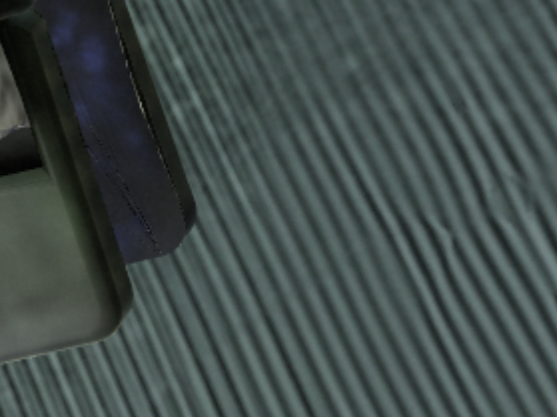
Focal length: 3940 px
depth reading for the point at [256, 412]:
21.0 inches.
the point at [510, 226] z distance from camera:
21.0 inches.
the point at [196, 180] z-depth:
22.0 inches.
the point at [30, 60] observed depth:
16.8 inches.
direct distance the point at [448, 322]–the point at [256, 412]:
1.1 inches.
